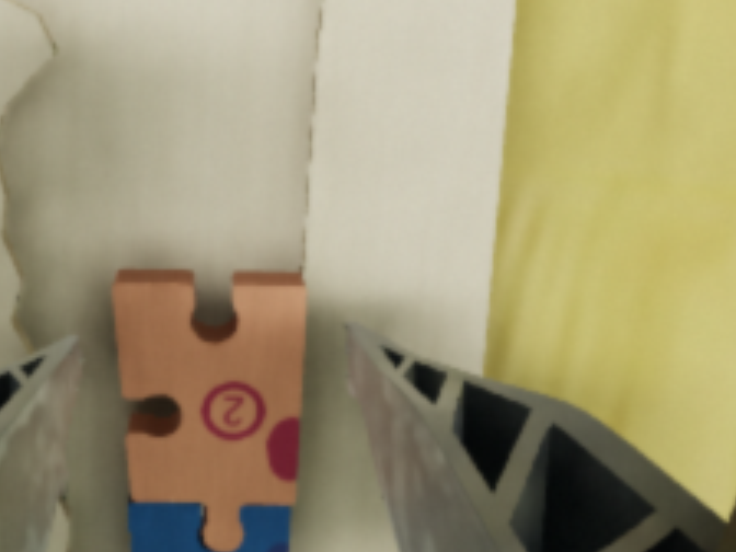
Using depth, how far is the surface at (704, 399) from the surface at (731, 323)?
15 mm
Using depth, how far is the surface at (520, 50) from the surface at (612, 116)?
19 mm
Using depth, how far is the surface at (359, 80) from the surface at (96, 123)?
41 mm
